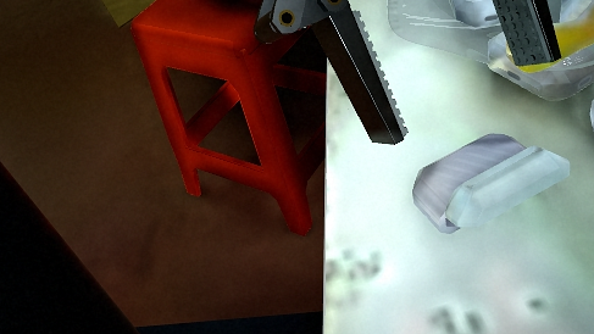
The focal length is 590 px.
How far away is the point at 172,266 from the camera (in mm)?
1264

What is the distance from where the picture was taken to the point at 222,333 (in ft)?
2.718

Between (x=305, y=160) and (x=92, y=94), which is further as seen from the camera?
(x=92, y=94)

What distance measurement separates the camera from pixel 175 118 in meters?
1.222

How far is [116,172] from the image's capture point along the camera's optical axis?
1526 millimetres

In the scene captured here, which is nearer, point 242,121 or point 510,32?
point 510,32

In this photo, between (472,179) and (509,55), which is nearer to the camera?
(472,179)

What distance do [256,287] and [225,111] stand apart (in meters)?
0.458

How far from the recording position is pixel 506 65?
1.059 ft

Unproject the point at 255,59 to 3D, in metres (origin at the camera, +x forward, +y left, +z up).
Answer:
(0.995, 0.071, 0.184)

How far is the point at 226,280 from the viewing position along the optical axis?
47.48 inches

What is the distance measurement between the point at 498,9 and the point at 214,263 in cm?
105.2

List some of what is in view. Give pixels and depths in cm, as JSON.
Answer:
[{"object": "red plastic stool", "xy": [201, 21], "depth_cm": 103.8}, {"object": "translucent container", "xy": [499, 62], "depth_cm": 32.7}, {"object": "case", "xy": [467, 193], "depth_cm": 24.4}]

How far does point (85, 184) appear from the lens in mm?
1518

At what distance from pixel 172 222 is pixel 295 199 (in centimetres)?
33.8

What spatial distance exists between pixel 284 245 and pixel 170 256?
0.851 ft

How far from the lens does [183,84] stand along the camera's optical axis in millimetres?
1744

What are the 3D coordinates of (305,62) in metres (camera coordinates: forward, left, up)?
(1.687, -0.024, 0.300)
